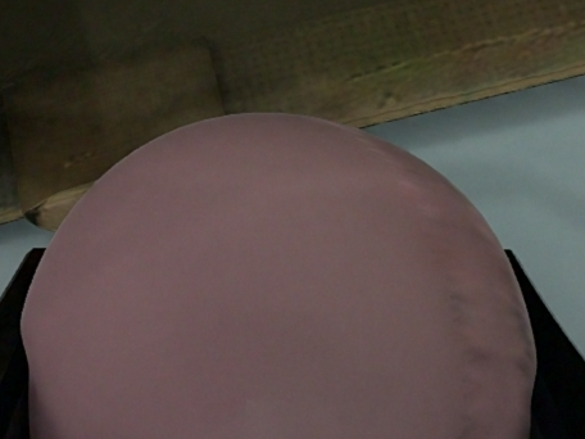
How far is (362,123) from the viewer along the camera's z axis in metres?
0.177

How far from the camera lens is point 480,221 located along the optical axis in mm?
114

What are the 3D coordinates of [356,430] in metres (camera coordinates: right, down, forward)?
(0.007, 0.024, 0.103)

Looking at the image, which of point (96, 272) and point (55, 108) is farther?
point (55, 108)

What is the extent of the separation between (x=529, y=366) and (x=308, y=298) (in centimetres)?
2.9

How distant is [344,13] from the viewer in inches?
7.39

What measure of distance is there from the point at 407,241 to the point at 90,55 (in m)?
0.105

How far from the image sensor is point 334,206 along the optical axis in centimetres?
10.6

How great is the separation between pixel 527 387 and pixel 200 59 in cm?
10.1

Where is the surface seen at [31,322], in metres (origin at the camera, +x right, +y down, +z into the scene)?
(-0.033, 0.013, 0.115)

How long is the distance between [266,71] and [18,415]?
9.5 centimetres

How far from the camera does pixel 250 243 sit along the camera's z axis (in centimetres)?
10.5

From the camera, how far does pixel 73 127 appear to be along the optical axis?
0.180 metres

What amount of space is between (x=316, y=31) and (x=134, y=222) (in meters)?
0.090

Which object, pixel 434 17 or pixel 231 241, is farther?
pixel 434 17

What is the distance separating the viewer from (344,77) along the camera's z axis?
181 mm

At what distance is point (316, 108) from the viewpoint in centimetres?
17.9

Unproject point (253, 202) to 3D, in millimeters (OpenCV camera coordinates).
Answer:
(-5, -2, 106)

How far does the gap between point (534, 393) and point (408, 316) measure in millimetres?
20

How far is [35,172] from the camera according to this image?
177mm

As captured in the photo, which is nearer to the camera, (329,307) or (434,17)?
(329,307)
